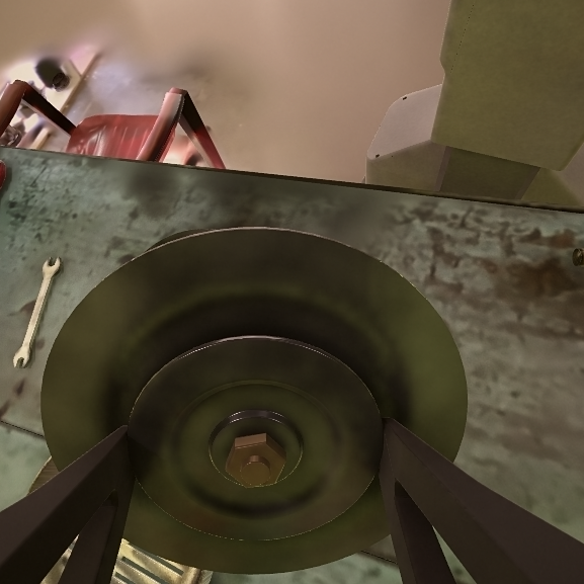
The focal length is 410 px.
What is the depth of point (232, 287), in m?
0.095
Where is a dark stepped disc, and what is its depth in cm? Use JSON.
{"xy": [258, 343], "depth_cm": 9.2}
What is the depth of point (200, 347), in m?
0.093
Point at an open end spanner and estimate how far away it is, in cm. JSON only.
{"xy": [25, 349], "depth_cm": 31.0}
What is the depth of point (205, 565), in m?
0.126
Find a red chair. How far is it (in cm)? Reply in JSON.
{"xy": [108, 136], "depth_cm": 124.3}
